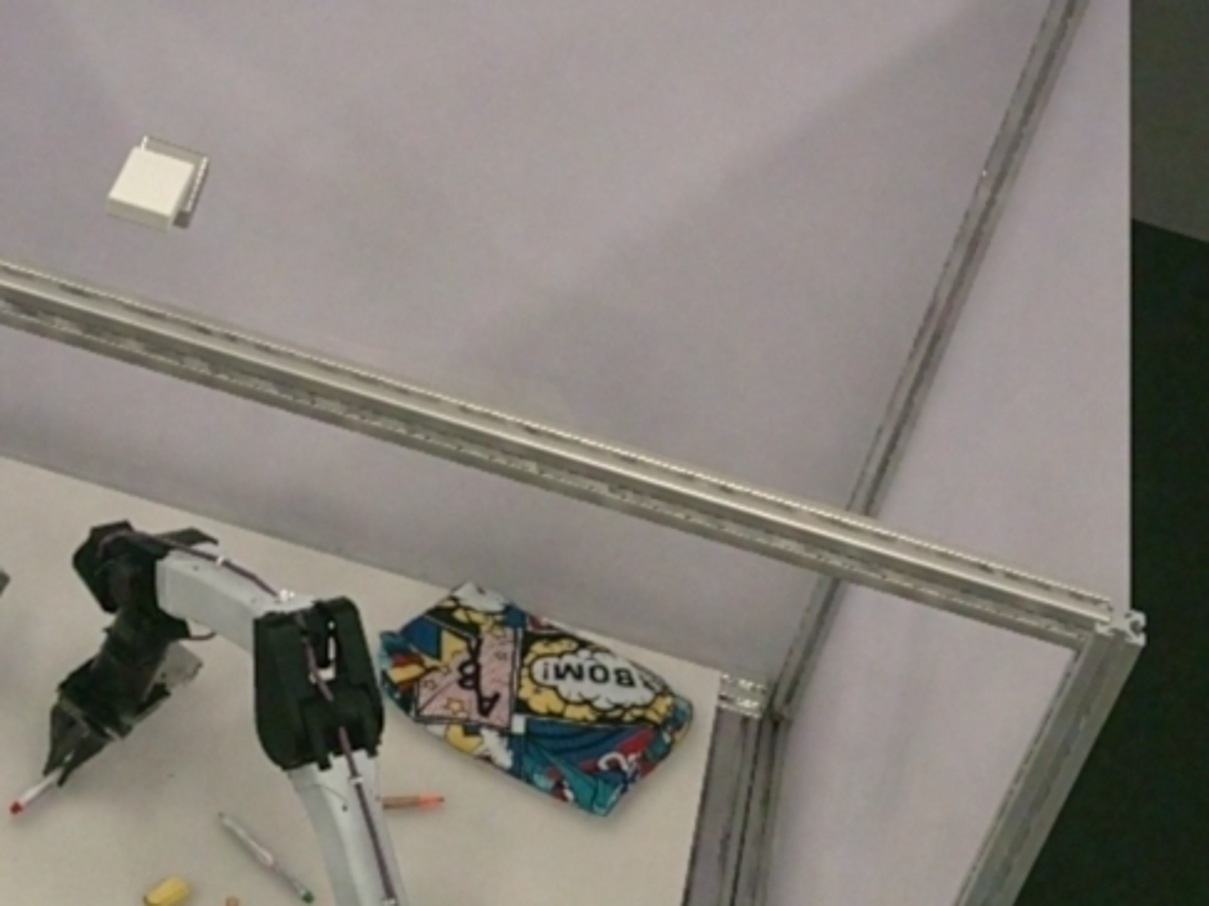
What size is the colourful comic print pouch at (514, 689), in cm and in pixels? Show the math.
Real size ≈ 29.7 cm
Endpoints: (396, 630), (659, 762)
Size in the image = √((659 - 396)² + (762 - 630)²) = 294 px
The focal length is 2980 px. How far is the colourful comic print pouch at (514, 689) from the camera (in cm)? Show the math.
Depth = focal length × real size / size in the image = 2980 × 29.7 / 294 = 301.0 cm
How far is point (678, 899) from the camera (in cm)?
289.4
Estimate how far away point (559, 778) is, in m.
2.945
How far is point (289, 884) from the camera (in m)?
2.766
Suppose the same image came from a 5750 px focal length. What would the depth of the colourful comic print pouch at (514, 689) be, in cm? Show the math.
Depth = focal length × real size / size in the image = 5750 × 29.7 / 294 = 580.9 cm
